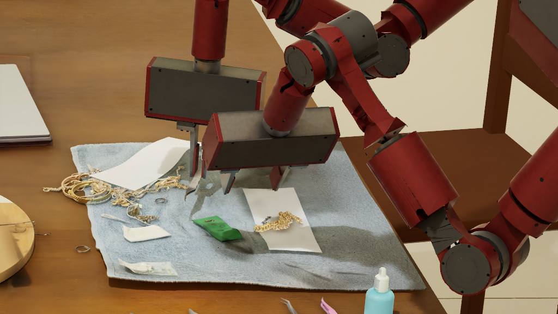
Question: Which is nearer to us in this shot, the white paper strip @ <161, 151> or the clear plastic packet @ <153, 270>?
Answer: the clear plastic packet

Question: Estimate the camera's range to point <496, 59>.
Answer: 3.82 m

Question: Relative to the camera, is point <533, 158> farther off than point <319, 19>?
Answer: no

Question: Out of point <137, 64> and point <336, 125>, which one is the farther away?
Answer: point <137, 64>

